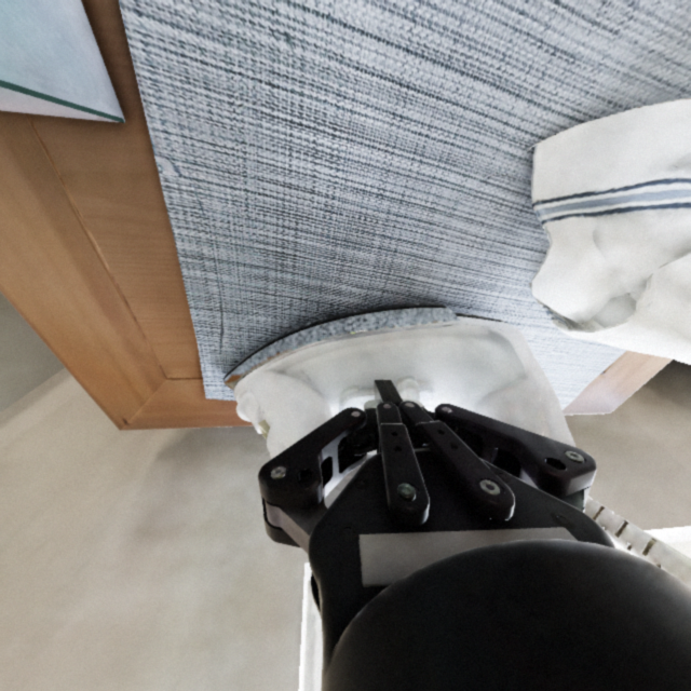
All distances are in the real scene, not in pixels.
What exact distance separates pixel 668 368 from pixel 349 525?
38.65 inches

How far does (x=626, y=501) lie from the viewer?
30.4 centimetres

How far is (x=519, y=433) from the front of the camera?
97 mm

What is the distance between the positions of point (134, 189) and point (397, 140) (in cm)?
16.0

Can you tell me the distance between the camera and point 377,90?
0.118 m

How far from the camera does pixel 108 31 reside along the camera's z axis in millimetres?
102

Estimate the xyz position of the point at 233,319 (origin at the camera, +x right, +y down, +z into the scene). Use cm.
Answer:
(-9.4, -2.2, 18.7)

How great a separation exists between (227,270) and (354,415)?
138 millimetres

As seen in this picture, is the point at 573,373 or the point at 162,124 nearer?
the point at 162,124

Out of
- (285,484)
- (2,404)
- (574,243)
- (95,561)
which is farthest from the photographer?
(2,404)

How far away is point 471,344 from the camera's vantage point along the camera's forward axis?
158mm

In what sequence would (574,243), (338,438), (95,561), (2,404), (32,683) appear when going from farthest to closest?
(2,404), (95,561), (32,683), (574,243), (338,438)

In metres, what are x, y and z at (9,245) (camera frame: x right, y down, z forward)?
(-0.218, -0.065, 0.144)

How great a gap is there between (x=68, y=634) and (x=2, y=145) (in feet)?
1.184

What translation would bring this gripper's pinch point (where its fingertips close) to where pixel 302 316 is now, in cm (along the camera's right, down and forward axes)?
(-6.5, -6.0, 2.2)

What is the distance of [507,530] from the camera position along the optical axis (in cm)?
6.1

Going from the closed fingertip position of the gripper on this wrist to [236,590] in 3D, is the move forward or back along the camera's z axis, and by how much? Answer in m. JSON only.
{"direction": "forward", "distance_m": 0.046}

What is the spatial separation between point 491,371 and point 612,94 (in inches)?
6.69

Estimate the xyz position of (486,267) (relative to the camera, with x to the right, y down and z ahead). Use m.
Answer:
(0.113, -0.063, 0.179)

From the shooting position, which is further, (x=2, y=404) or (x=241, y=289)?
(x=2, y=404)

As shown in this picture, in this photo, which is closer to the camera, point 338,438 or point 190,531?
point 338,438

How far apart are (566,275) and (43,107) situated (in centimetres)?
27.6

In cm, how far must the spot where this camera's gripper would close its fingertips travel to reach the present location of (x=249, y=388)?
10.3

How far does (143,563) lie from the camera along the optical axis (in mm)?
225

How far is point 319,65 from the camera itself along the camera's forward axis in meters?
0.111

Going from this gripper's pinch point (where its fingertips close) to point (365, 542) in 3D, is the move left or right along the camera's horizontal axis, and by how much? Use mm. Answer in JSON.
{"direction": "left", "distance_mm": 23}

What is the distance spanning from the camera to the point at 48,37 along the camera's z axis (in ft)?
0.275
